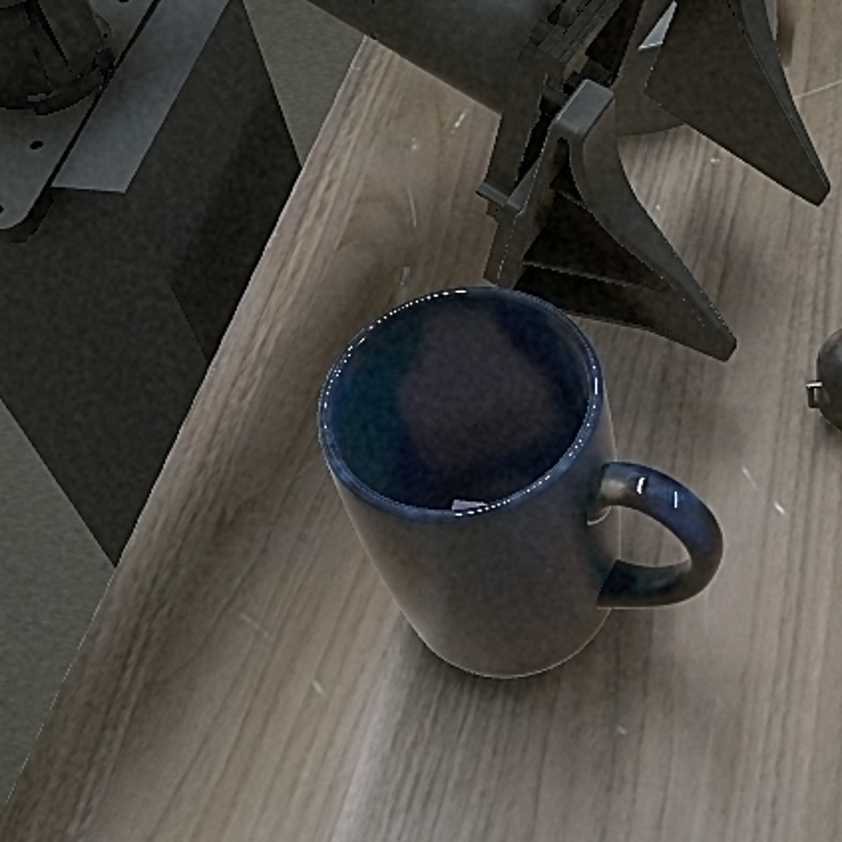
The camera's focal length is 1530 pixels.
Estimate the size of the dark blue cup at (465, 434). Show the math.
Actual size ≈ 12.1 cm
Opposite edges: (381, 316), (601, 624)
Size in the image = √((601 − 381)² + (624 − 316)²) = 379 px
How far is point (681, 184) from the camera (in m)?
0.62
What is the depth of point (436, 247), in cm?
61.6
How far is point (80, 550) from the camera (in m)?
1.61
